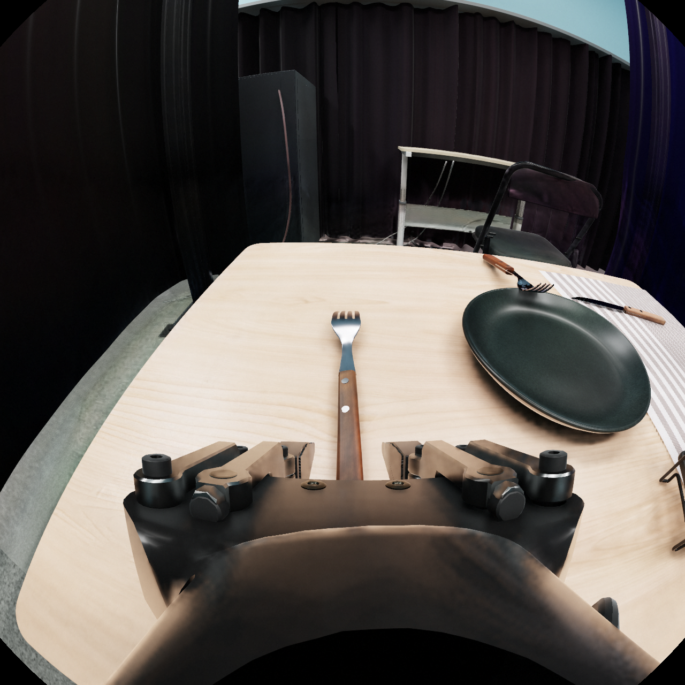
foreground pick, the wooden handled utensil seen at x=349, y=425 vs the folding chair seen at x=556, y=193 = the wooden handled utensil
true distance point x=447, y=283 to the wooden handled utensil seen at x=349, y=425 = 10.7 inches
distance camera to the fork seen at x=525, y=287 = 12.8 inches
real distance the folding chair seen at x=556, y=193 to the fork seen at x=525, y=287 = 29.4 inches
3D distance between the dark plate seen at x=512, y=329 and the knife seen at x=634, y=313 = 11.3 inches
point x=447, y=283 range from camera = 15.4 inches
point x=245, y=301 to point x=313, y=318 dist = 3.6 inches
